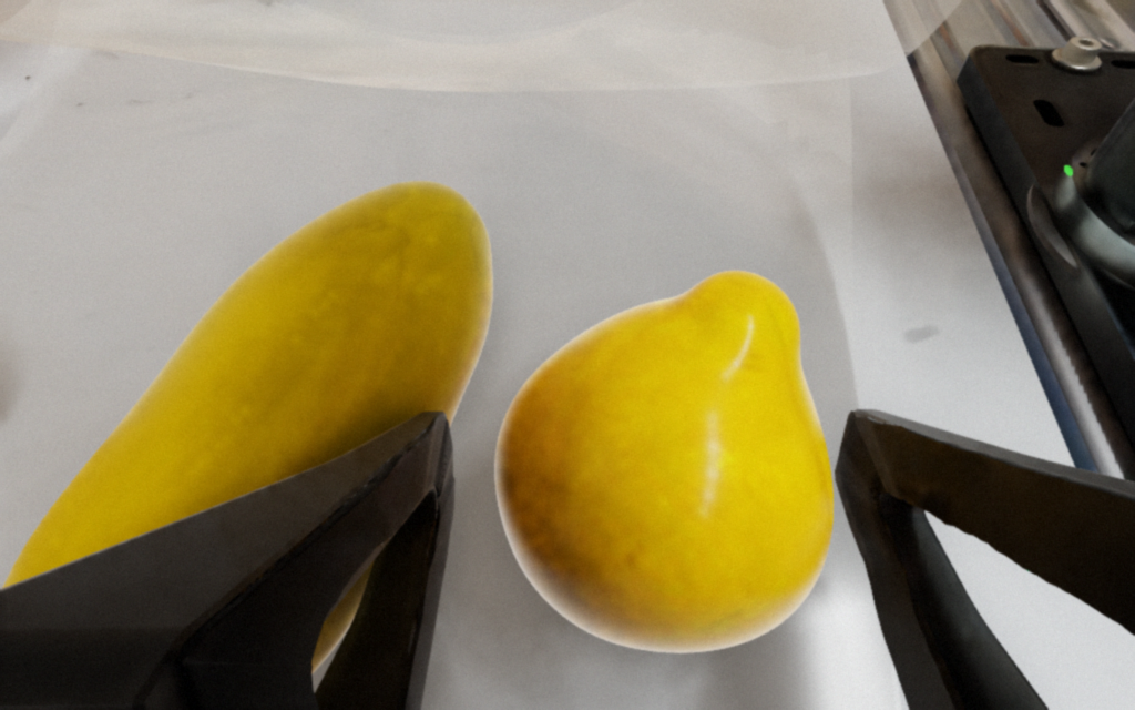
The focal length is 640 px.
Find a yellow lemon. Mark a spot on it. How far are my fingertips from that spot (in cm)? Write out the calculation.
Where the fingertips would meet: pixel (648, 450), depth ≈ 11.4 cm
Yellow lemon: pixel (626, 510), depth ≈ 7.9 cm
Ahead = object depth − fingertip depth = 7.9 − 11.4 = -3.5 cm
Right of the fingertips ≈ -0.7 cm
Down from the fingertips ≈ 0.2 cm
Distance = √(ahead² + right² + down²) = √((-3.5)² + (-0.7)² + 0.2²) = 3.6 cm
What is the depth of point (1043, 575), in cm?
6.7
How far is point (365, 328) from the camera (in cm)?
11.0
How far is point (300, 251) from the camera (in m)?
0.122
